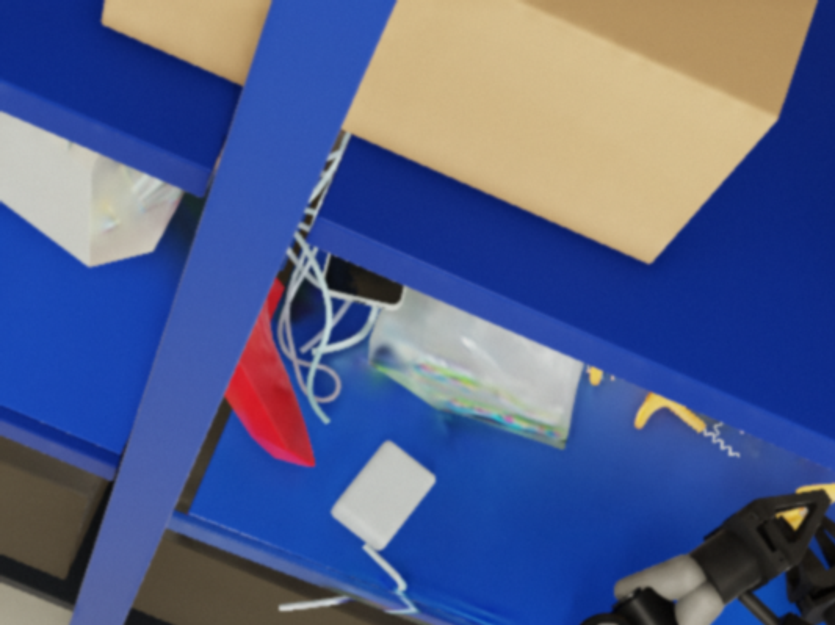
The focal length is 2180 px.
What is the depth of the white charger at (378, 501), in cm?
201.6
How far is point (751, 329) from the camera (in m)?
1.407
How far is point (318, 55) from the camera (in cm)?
109.3
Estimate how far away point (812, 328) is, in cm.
141.9
